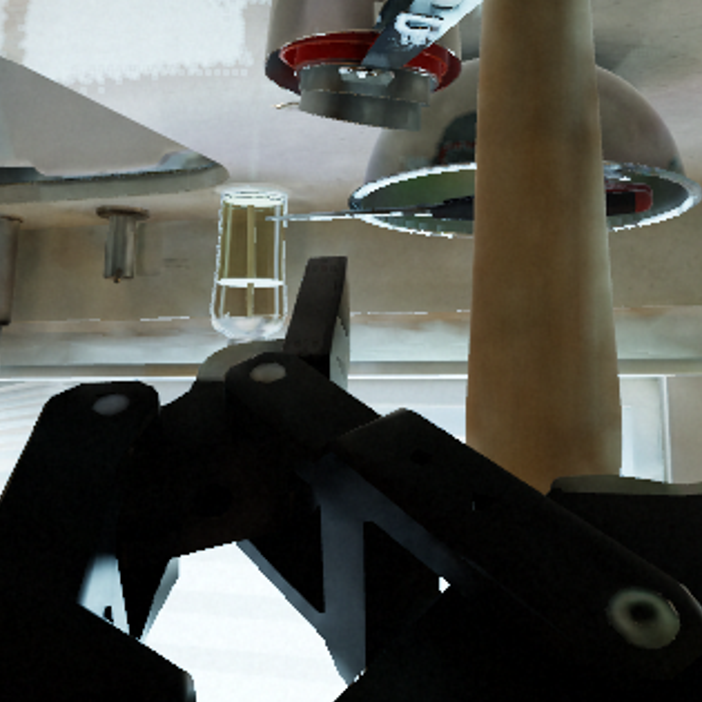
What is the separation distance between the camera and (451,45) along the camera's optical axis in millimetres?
323

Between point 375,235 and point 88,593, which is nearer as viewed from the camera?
point 88,593

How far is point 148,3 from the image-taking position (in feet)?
1.28

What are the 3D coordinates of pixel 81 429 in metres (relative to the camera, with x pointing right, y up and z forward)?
(-0.031, -0.008, 0.105)

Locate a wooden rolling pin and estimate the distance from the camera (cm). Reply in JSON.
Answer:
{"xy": [529, 317], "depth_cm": 19.6}

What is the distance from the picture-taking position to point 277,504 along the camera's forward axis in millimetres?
116

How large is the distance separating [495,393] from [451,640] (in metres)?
0.12

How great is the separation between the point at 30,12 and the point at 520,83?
0.981 ft

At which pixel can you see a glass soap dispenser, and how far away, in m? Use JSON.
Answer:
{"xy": [246, 270], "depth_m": 0.761}

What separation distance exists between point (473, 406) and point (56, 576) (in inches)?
5.27

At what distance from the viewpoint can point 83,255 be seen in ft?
3.23

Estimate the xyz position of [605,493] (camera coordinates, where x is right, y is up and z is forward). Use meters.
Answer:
(0.028, -0.016, 0.096)

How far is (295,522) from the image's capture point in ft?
0.39

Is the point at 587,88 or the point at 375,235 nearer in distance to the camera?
the point at 587,88

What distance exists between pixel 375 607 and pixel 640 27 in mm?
380

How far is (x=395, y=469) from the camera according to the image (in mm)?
88

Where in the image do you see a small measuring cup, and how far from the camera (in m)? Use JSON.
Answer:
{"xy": [391, 117], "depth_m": 0.336}

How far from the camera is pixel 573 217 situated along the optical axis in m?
0.20

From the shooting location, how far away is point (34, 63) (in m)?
0.47
